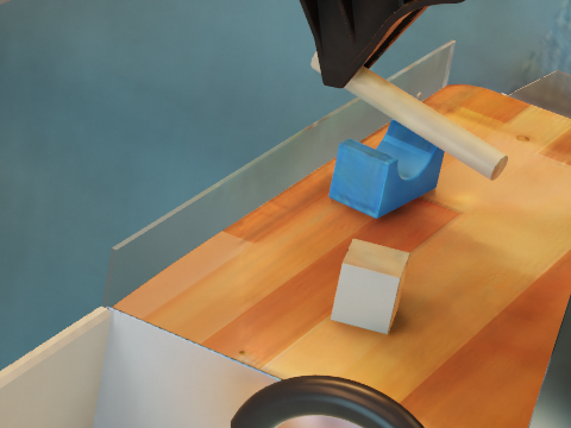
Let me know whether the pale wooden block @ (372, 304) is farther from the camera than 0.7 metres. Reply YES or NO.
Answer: YES
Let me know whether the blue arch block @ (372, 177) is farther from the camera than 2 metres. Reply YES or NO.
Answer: NO
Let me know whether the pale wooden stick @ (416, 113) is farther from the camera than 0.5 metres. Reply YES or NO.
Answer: YES
